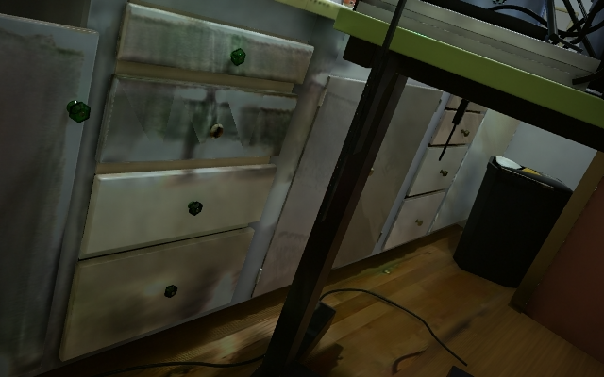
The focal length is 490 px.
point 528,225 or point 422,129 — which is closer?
point 422,129

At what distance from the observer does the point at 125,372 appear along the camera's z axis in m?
1.137

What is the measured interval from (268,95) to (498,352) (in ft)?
4.306

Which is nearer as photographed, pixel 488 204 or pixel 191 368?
pixel 191 368

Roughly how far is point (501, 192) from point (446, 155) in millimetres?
330

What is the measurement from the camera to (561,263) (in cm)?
199.1

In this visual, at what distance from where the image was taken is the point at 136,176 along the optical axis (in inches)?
34.50

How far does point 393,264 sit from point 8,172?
166.6 cm

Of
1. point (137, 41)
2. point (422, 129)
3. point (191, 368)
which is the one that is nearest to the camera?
point (137, 41)

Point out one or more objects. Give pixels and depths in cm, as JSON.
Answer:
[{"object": "drawer", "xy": [135, 196], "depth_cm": 89.5}]

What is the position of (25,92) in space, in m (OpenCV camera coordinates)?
(-0.384, -0.133, 0.679)

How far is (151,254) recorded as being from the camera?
1.005m

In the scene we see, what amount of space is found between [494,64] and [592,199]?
1654 mm

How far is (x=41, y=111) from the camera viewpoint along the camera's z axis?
70.7cm

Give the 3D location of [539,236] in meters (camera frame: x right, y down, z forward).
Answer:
(1.046, 0.210, 2.156)

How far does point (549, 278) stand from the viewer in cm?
202.3

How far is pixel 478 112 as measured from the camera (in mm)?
2078

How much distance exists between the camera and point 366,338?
5.135 ft
